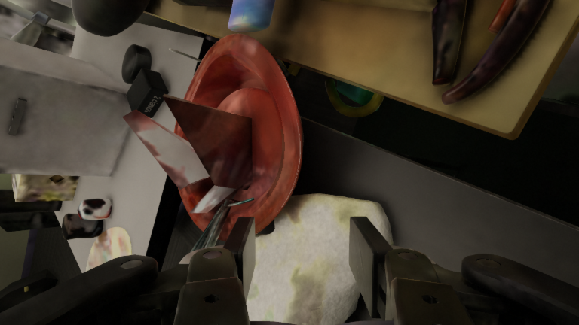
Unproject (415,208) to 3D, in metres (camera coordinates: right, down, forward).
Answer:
(0.083, 0.030, 0.203)

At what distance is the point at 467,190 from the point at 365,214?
0.06m

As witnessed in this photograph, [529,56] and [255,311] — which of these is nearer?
[529,56]

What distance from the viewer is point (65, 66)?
28.07 inches

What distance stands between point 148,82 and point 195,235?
3.991 feet

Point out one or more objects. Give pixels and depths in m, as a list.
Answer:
- reddish-brown triangular shard (211, 150): 0.237 m

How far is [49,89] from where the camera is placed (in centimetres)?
56.3

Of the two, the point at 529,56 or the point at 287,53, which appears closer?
the point at 529,56

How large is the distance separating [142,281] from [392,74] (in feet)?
0.58

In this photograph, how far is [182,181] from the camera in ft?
0.91

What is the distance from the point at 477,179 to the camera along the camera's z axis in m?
0.81

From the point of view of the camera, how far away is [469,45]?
167 millimetres

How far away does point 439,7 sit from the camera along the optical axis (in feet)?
0.54

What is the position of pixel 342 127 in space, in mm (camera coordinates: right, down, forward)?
(190, -125, 1098)

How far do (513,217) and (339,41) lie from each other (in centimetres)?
15.6

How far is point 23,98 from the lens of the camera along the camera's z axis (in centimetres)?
54.9

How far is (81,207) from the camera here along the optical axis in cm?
71.0

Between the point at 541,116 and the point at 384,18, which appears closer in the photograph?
the point at 384,18
